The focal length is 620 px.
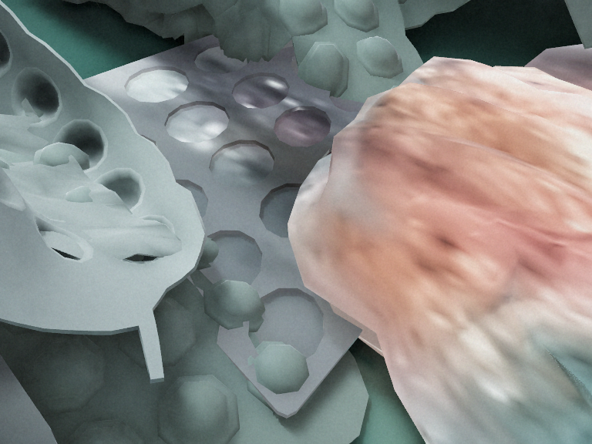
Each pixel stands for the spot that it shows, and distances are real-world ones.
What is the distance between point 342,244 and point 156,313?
4.8 cm

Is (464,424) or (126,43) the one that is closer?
(464,424)

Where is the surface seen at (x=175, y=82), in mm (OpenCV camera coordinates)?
(-45, -52, 228)

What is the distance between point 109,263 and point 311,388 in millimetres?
58

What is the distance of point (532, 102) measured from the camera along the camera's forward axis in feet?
0.600

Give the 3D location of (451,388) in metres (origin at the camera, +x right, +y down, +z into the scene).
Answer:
(0.034, 0.037, 0.135)

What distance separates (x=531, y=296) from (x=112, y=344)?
0.098 metres

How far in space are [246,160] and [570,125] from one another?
0.099m

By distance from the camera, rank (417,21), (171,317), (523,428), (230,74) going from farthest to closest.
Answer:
(417,21)
(230,74)
(171,317)
(523,428)

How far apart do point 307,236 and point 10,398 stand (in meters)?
0.075

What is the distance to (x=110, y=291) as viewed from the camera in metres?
0.139

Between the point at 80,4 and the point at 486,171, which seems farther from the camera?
the point at 80,4

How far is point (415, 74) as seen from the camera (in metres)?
0.194

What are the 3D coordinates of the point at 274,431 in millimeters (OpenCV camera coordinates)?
(-5, 50, 147)

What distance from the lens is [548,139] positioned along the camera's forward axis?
0.169m

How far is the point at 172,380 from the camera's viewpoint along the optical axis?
0.488 feet

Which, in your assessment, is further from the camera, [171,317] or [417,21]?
[417,21]

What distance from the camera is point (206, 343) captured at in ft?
0.511

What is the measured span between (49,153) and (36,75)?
0.095 ft

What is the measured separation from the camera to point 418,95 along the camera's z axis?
0.179 meters

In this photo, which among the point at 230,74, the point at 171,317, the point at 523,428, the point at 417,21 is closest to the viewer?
the point at 523,428

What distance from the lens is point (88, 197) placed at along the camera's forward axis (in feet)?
0.567

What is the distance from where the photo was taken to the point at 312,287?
15.4cm
